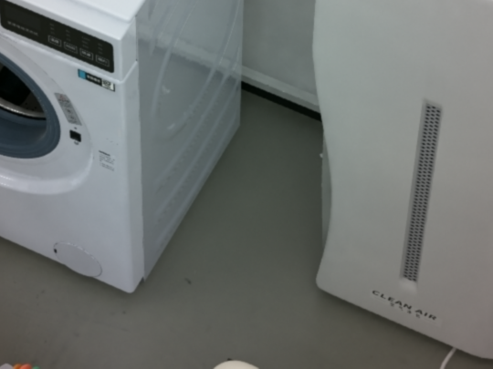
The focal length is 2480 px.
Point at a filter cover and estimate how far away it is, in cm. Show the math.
Position in the image: (82, 258)
Edge pixels: (54, 245), (100, 273)
Size in pixels = √((100 - 54)² + (273 - 245)²) = 54 px
Physical size ≈ 9.8 cm
Depth = focal length · physical size / size in pixels = 2480 · 9.8 / 54 = 450.1 cm
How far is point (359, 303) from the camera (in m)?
4.541
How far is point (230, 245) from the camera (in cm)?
466.7
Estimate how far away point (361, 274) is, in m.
4.459
